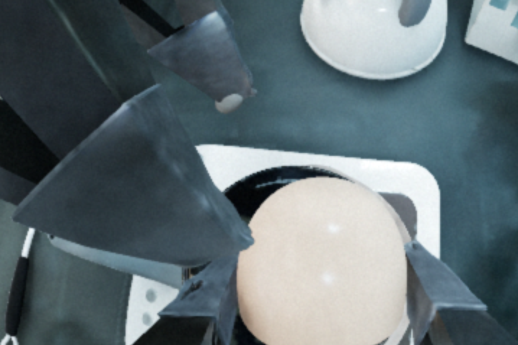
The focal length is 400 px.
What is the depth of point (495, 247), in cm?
24.8
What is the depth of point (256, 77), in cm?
30.8
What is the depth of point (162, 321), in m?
0.08
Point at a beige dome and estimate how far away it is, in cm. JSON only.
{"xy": [322, 246], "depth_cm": 8.4}
